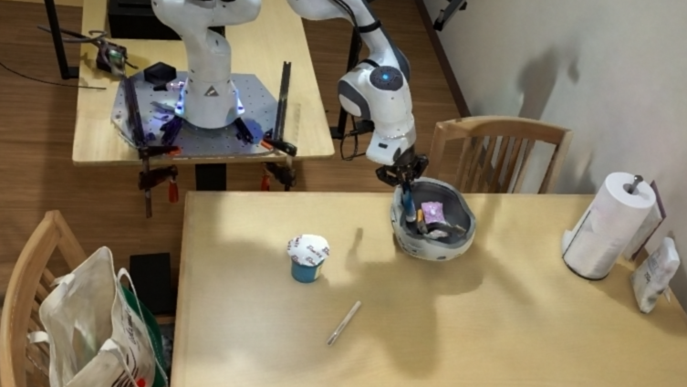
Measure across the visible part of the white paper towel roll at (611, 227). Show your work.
Actual span ~ 13.1 cm
Opposite edges: (586, 210), (630, 240)
Span in the image = sqrt((630 - 586)**2 + (240 - 210)**2) = 53 px
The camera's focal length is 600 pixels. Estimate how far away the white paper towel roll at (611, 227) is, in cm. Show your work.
Depth = focal length * actual span / span in the image = 600 * 13.1 / 53 = 148.3 cm
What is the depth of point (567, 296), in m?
1.582
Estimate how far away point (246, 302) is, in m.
1.376
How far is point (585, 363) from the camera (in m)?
1.438
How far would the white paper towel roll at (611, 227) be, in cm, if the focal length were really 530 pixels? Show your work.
Depth = focal length * actual span / span in the image = 530 * 13.1 / 53 = 131.0 cm
